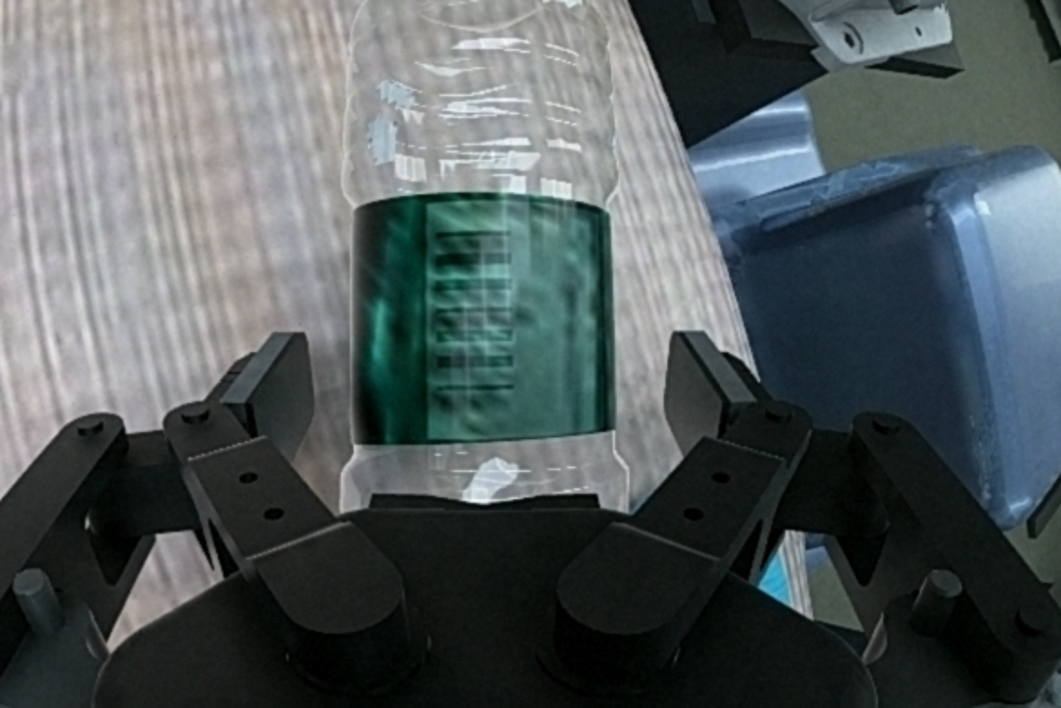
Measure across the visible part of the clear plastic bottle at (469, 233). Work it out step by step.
Real size: about 5.5 cm
Endpoints: (351, 233), (611, 233)
Size in the image = 611 - 351 = 260 px
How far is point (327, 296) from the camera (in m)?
0.177
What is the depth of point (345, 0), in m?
0.192
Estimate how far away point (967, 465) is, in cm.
28.6
